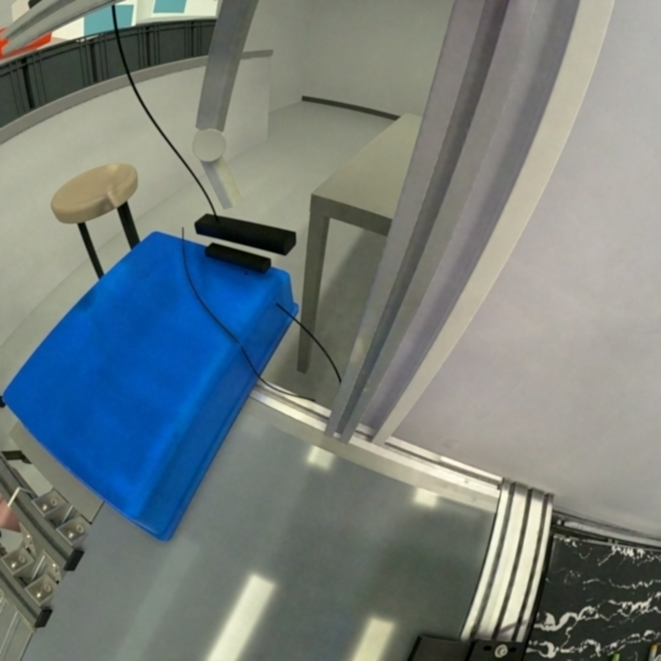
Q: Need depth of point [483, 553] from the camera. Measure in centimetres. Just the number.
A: 28.0
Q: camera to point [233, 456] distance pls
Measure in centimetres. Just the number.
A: 32.8
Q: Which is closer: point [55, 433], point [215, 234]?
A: point [55, 433]
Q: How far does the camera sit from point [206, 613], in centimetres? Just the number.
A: 21.6
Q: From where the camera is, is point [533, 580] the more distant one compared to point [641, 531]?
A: No.
